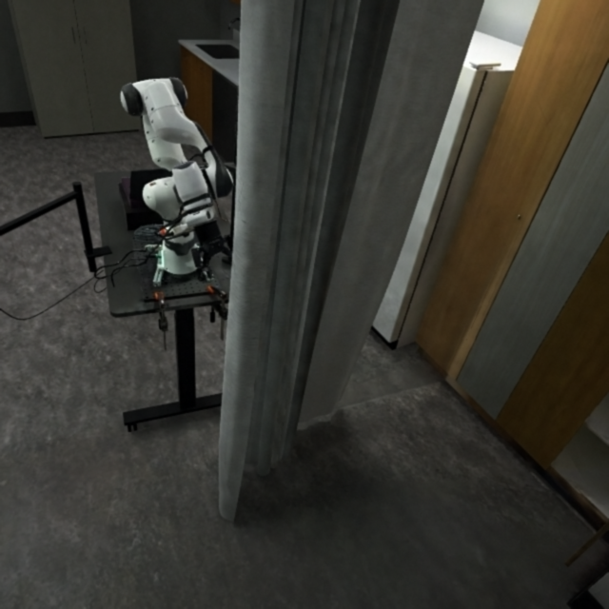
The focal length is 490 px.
| the wooden door at column 531, row 136 vs the grey curtain at column 308, row 88 depth delta | 0.9 m |
| lens-to-point at column 84, row 322 distance | 3.0 m |
| est. distance the grey curtain at column 308, row 88 to the wooden door at column 531, row 136 | 1.3 m |
| the point at column 294, row 445 camera range | 2.5 m |
| distance camera to the point at column 387, row 182 | 1.7 m |
| the point at column 313, row 554 camera range | 2.1 m |
| estimated depth of the point at column 584, row 127 | 1.9 m |
